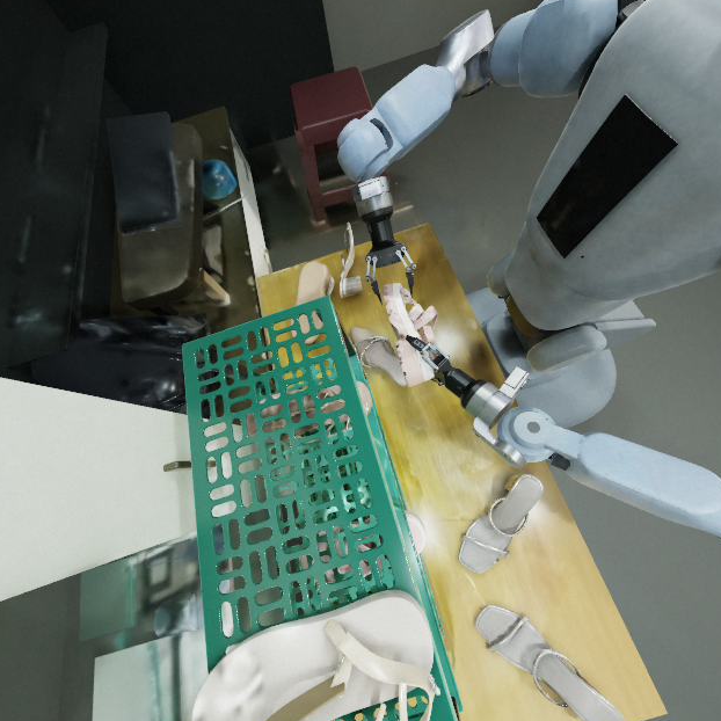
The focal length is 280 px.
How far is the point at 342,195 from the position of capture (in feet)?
4.772

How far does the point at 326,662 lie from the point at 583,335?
0.640m

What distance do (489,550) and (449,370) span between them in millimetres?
447

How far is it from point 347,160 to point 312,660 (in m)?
0.723

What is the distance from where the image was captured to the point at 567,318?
474 millimetres

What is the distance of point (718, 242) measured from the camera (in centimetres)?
26.2

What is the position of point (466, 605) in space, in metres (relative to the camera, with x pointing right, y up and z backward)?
(0.245, -0.565, -0.644)

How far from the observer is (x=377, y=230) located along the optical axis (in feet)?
1.904

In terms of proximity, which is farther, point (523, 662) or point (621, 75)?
point (523, 662)

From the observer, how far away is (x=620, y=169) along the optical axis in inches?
11.23

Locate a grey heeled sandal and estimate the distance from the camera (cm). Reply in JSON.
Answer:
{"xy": [510, 643], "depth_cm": 60.3}

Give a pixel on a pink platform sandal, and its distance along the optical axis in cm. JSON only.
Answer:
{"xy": [397, 319], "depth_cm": 64.4}

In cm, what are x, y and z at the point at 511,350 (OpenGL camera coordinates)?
(47.1, 3.2, -86.4)

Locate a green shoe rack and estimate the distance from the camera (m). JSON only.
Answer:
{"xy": [381, 495], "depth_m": 0.333}

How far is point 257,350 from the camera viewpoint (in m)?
0.417

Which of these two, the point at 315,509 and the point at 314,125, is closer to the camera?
the point at 315,509

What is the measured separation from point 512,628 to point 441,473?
1.113 feet

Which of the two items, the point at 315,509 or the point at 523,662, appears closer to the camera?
the point at 315,509

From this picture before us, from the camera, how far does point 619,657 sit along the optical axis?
0.582m

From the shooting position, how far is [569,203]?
0.346 m

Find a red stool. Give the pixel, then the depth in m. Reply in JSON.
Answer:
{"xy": [321, 123], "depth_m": 1.179}
